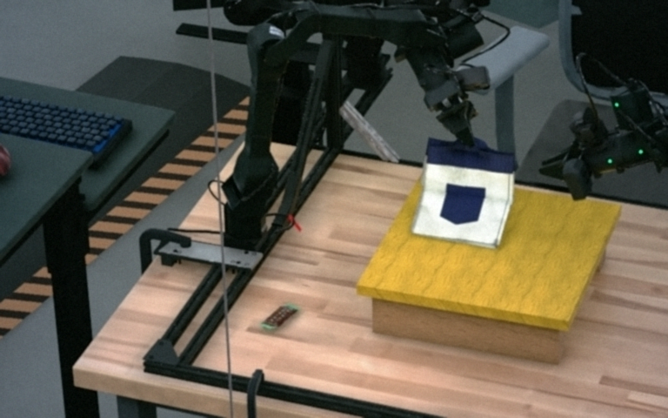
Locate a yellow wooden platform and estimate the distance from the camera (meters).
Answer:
(490, 304), 4.233 meters

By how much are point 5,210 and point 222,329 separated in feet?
1.391

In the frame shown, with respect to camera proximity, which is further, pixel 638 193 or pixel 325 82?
pixel 638 193

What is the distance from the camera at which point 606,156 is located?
4.320m

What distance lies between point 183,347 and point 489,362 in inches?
20.10

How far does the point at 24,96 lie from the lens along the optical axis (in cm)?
493.1

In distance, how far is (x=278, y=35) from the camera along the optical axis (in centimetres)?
435.3

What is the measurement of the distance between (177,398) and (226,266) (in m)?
0.331

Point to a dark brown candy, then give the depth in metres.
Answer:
(290, 311), 4.394 metres

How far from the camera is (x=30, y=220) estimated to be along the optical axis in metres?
4.399

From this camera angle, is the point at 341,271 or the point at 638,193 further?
the point at 638,193

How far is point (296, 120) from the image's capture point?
517.0 cm

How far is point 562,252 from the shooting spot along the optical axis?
4.356 metres

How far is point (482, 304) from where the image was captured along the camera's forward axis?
423.3 cm

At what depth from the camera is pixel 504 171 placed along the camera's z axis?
4398mm

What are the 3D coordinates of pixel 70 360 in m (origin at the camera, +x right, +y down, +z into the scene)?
(-0.476, 0.273, 4.711)

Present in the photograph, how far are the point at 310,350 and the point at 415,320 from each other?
18.0cm

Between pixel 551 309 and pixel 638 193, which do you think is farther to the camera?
pixel 638 193

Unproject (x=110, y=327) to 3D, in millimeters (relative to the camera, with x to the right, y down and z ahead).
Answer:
(-376, 200, 4389)
